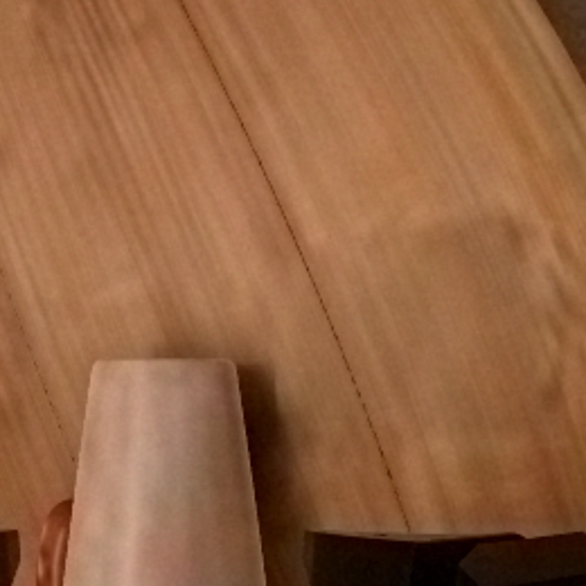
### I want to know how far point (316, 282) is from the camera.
11.3 in

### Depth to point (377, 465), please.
11.1 in

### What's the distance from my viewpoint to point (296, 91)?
11.3 in

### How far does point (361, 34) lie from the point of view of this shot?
10.9 in

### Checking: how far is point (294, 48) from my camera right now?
11.2 in

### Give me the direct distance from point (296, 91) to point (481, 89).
3.2 in

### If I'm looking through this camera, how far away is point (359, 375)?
11.2 in

